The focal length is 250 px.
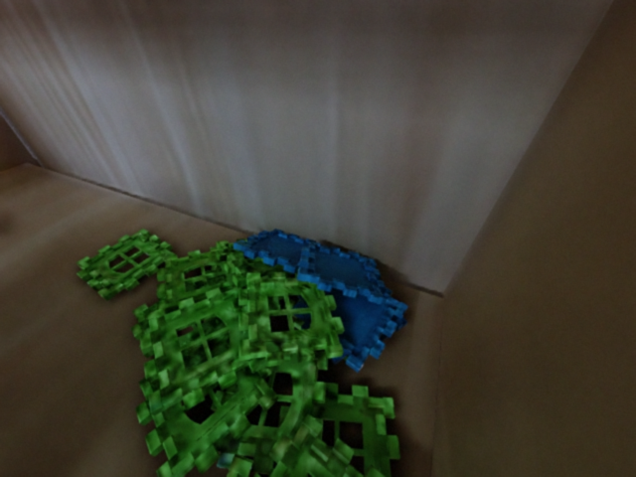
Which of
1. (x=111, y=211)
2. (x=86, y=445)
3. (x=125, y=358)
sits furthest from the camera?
(x=111, y=211)

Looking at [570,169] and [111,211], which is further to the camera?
[111,211]

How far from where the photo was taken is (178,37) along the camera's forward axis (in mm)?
144

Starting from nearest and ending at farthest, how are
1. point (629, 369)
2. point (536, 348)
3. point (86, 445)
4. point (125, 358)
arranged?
1. point (629, 369)
2. point (536, 348)
3. point (86, 445)
4. point (125, 358)

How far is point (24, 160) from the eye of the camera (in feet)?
1.003

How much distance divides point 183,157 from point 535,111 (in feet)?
0.724

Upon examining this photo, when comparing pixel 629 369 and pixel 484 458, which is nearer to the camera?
pixel 629 369

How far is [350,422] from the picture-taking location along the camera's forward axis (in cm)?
11.8

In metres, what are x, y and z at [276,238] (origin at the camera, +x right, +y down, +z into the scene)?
(-0.032, 0.000, 0.195)

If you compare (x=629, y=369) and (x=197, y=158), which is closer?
(x=629, y=369)

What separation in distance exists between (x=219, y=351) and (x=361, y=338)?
75 millimetres

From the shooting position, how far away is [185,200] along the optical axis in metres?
0.238

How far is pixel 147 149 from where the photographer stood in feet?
0.707

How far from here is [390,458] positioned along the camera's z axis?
10.7 centimetres

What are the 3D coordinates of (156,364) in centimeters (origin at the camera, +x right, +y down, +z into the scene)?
(-7.3, 5.7, 11.5)

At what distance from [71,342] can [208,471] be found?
11.0 cm

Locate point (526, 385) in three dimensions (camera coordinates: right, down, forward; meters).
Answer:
(0.053, 0.038, 0.065)

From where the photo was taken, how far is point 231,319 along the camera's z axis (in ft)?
0.447

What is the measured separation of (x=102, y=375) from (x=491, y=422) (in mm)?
174

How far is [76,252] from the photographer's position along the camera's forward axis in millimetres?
197

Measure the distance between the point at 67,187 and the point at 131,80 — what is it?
6.74 inches

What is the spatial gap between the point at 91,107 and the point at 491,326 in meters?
0.314

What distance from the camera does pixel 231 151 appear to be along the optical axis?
17.9 centimetres
